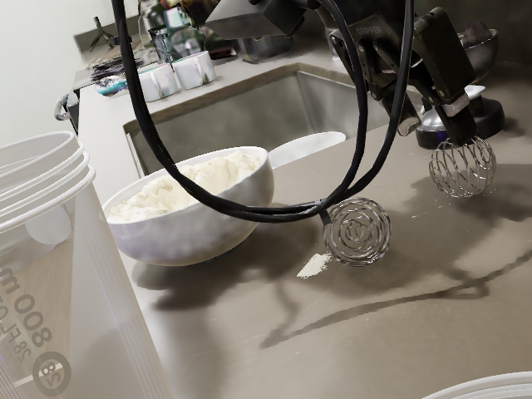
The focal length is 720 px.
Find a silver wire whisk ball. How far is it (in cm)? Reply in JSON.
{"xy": [372, 203], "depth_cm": 53.4}
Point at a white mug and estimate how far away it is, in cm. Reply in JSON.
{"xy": [194, 71], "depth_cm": 162.6}
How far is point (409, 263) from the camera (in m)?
0.531
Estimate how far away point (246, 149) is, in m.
0.707
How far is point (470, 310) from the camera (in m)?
0.447
